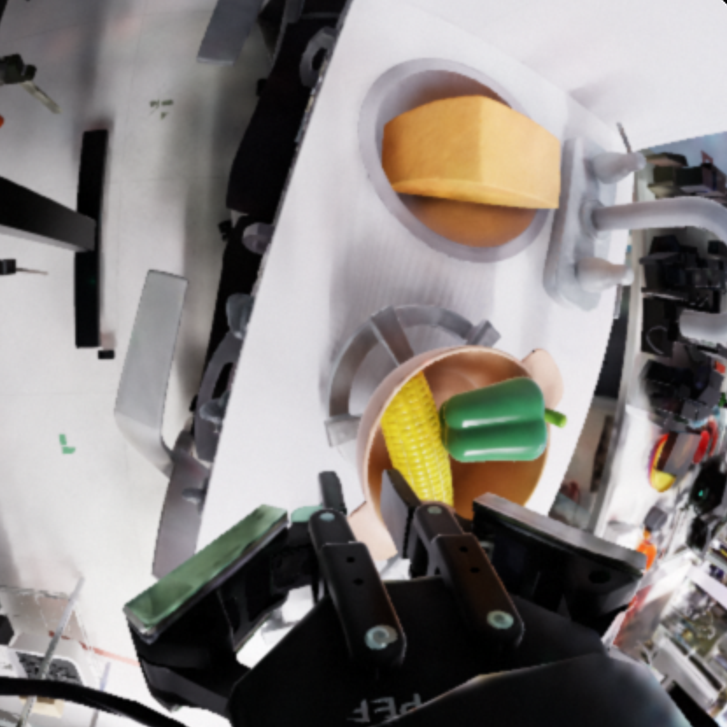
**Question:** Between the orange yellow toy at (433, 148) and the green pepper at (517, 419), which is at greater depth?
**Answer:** The orange yellow toy is farther.

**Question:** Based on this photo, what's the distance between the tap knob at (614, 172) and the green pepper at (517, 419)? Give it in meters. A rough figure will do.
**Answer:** Roughly 0.24 m.

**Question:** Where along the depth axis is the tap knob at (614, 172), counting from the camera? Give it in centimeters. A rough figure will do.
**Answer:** I'd say 28 cm.

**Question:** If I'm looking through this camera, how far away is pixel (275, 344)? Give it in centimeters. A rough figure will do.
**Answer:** It's 26 cm away.

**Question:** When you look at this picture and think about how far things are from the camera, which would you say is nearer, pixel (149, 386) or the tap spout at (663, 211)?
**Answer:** The tap spout at (663, 211), it seems.

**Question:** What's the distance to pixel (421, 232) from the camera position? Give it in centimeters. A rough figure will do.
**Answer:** That's 28 cm.

